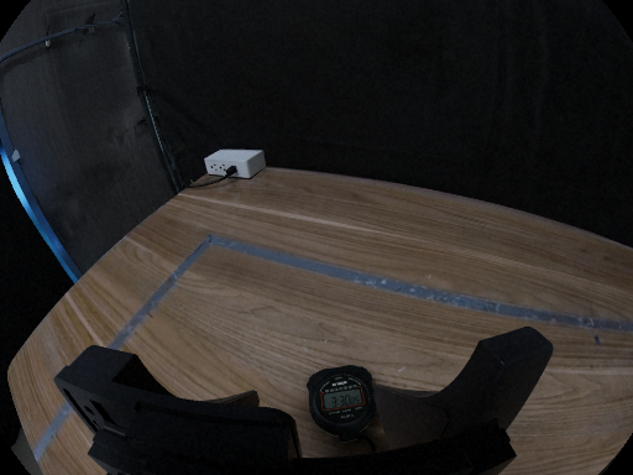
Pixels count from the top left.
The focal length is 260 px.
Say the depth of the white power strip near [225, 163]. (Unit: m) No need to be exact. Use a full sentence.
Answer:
The white power strip near [225, 163] appears at a camera distance of 0.55 m.
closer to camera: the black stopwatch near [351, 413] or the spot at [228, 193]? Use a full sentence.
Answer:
Of the spot at [228, 193] and the black stopwatch near [351, 413], the one nearer the lens is the black stopwatch near [351, 413].
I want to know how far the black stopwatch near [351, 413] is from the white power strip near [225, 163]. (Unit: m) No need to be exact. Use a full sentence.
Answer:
The distance separating the black stopwatch near [351, 413] and the white power strip near [225, 163] is roughly 0.55 m.
